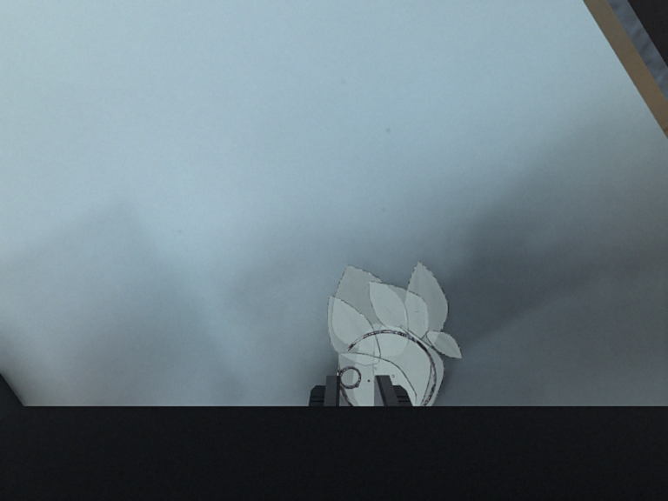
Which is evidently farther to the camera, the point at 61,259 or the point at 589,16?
the point at 61,259

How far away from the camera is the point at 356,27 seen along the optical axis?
0.190 meters

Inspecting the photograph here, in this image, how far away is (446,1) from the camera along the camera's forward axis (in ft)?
0.615

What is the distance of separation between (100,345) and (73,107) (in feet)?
0.393

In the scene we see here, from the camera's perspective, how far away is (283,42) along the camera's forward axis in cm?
19.2

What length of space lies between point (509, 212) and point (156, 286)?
0.595ft

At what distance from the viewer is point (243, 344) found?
0.712ft

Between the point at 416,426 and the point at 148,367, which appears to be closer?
the point at 416,426

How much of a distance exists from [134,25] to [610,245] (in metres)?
0.252

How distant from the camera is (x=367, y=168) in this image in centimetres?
20.1

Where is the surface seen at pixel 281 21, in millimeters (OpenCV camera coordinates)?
(-24, -106, 190)

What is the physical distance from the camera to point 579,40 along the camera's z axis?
18.9cm

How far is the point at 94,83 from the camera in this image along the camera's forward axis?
0.195 m

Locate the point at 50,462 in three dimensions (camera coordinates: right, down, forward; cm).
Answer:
(-2.4, 1.8, 3.5)

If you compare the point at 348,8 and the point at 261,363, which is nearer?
the point at 348,8

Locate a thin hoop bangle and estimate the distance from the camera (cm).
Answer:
[364,337], 21.1 cm

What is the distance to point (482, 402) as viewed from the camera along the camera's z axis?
0.729 ft

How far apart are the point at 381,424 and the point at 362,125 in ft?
0.575
